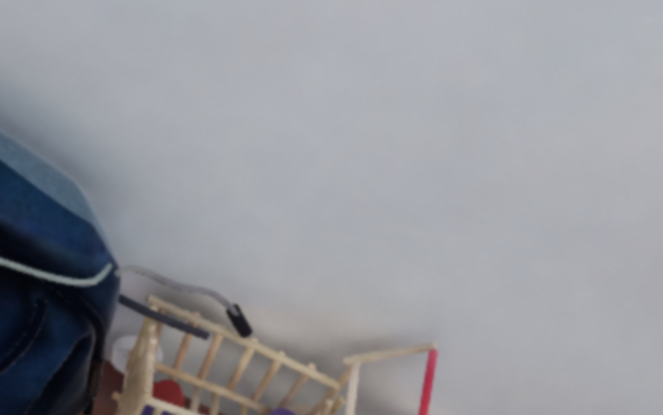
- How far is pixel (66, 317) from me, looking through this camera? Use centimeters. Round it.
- approx. 82 centimetres
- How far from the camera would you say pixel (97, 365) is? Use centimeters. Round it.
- approx. 87 centimetres
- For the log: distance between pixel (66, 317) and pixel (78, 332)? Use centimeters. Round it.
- approx. 1 centimetre
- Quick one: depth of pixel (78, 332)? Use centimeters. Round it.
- approx. 83 centimetres
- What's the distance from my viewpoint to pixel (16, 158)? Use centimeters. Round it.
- approx. 82 centimetres
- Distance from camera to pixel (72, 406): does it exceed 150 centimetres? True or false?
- false
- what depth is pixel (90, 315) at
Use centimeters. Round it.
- approx. 83 centimetres
